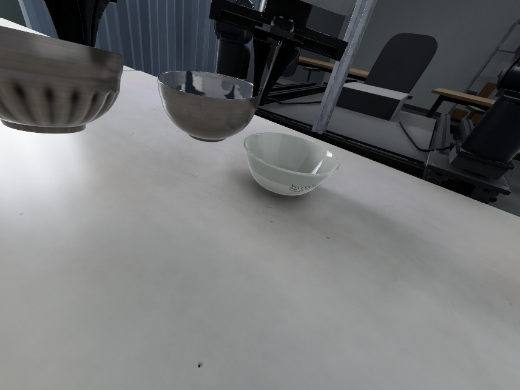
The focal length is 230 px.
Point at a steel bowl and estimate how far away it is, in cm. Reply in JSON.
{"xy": [195, 98], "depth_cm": 25.9}
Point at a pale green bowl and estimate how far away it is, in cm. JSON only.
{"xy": [291, 154], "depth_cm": 36.5}
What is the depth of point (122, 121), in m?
0.438
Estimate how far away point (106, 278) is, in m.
0.183
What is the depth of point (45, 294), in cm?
16.6
